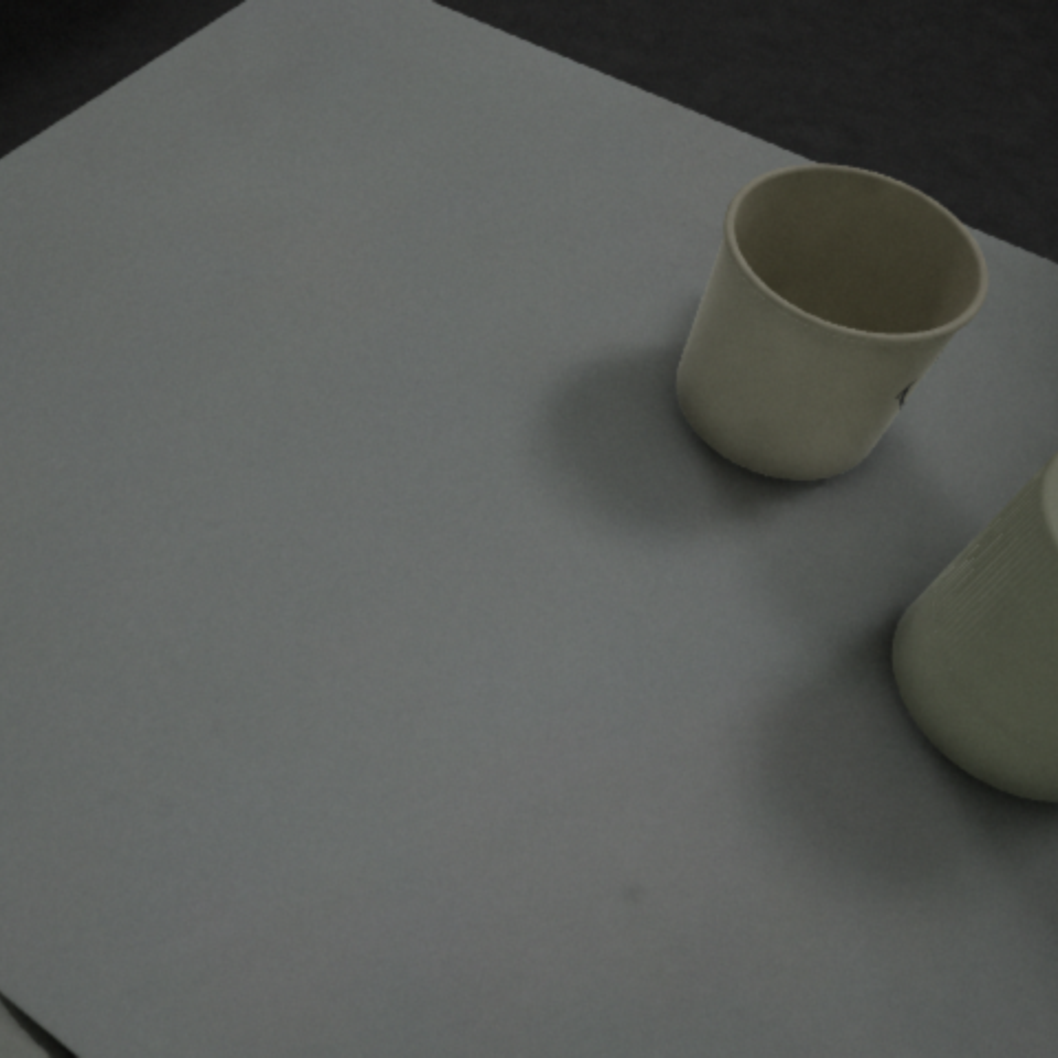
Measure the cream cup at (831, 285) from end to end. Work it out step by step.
Physical size ≈ 12.2 cm
Endpoints: (708, 445), (909, 185)
Apparent size = √((909 − 708)² + (445 − 185)²) = 329 px
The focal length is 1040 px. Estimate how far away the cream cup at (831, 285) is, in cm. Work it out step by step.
Depth = focal length × physical size / apparent size = 1040 × 12.2 / 329 = 38.6 cm
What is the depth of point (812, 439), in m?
0.393
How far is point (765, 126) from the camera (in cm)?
183.1
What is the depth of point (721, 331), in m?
0.386
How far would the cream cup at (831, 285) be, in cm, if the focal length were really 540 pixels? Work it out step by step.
Depth = focal length × physical size / apparent size = 540 × 12.2 / 329 = 20.0 cm
